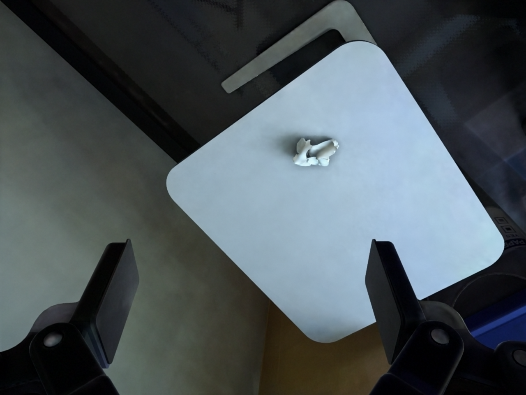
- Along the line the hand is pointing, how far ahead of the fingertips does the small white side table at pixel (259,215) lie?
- Roughly 36.5 centimeters.
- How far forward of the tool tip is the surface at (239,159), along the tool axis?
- Around 37.5 centimeters to go.
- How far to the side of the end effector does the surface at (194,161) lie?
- Looks like 9.4 centimeters left.
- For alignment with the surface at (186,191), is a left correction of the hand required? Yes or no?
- yes
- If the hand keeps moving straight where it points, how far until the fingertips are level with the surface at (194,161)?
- Approx. 38.1 centimeters.
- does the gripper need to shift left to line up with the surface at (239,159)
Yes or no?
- yes
